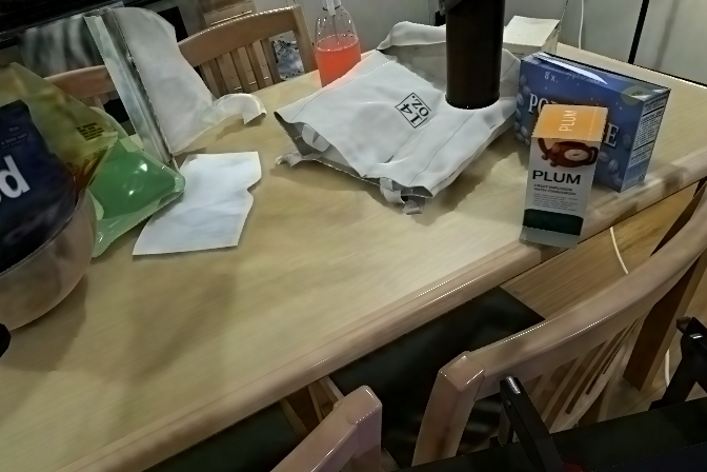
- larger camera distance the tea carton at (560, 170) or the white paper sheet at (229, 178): the white paper sheet
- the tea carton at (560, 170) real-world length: 17.4 centimeters
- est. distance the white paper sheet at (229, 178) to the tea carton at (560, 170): 52.1 centimeters
